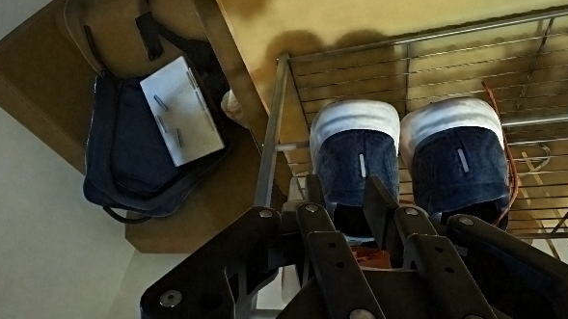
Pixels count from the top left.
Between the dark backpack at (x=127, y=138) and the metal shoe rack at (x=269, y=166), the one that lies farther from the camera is the dark backpack.
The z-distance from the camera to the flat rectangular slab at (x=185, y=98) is 92.8 centimeters.
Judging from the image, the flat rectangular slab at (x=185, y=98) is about 29.7 centimeters long.
